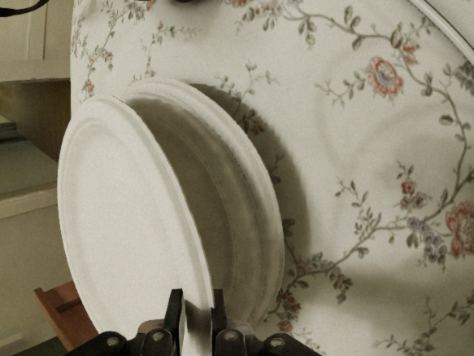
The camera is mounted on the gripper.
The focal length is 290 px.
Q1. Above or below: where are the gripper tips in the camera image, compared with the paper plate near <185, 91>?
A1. The gripper tips appear below the paper plate near <185, 91> in the camera image.

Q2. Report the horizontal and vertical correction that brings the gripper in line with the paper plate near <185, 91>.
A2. Needs 0.4 inches to the left and 4.8 inches up to point at the paper plate near <185, 91>.

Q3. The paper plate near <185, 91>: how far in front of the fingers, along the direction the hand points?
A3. About 2.7 inches along the axis.

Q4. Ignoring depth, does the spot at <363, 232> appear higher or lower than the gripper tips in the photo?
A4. The spot at <363, 232> is higher in the photo.

